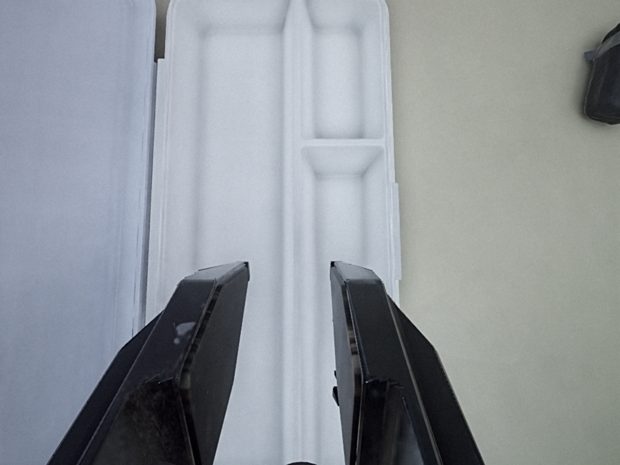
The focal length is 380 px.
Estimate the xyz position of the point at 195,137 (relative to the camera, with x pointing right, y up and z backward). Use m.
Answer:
(-0.047, 0.039, -0.154)

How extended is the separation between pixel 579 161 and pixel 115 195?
186 mm

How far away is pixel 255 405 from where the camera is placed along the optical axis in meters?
0.143

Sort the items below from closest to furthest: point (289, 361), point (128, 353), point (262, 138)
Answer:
1. point (128, 353)
2. point (289, 361)
3. point (262, 138)

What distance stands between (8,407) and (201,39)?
0.485ft

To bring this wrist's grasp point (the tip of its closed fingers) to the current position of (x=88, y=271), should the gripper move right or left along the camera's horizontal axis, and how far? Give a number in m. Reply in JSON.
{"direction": "left", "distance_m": 0.069}

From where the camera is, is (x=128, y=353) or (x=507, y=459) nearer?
(x=128, y=353)

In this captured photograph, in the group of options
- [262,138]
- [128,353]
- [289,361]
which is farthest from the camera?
[262,138]

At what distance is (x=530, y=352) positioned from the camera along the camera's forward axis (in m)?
0.149

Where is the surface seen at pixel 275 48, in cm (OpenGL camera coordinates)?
(-1.5, 7.9, -16.2)

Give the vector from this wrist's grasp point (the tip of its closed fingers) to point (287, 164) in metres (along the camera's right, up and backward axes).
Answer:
(-0.003, 0.036, -0.039)

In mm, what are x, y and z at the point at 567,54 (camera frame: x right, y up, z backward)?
(112, 78, -165)

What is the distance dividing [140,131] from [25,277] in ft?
0.203

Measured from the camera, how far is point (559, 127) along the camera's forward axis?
0.160m

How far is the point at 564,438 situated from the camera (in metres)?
0.145

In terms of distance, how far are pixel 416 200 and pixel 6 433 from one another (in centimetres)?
15.5

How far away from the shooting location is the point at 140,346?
0.067m

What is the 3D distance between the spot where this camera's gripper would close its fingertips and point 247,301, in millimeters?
49

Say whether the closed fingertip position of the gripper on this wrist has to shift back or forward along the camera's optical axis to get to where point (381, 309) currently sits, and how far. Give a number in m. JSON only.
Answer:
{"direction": "back", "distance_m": 0.040}

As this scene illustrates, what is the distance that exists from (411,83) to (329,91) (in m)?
0.036

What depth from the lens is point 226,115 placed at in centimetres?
15.8

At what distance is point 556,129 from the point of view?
160 millimetres

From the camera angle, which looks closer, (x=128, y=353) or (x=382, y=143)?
(x=128, y=353)

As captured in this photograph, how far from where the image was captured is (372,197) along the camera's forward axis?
0.480ft

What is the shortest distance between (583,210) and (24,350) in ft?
0.677

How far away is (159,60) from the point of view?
0.142 metres

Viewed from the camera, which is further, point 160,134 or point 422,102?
point 422,102
